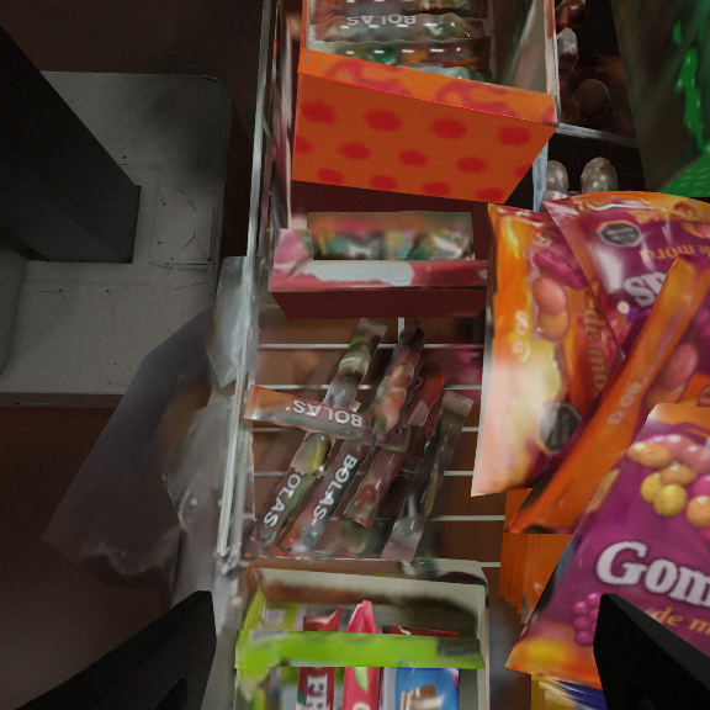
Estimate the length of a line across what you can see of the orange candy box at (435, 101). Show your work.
Real size ≈ 11.3 cm
Edge pixels: (297, 101), (559, 101)
Size in pixels = 559 - 297 = 262 px
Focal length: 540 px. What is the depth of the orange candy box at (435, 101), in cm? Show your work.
Distance from the camera = focal length · real size / size in pixels = 540 · 11.3 / 262 = 23.3 cm
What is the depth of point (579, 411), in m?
0.209
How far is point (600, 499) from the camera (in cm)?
19.4
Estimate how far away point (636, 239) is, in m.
0.218
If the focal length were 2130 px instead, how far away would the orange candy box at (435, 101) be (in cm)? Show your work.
Distance from the camera = focal length · real size / size in pixels = 2130 · 11.3 / 262 = 91.9 cm
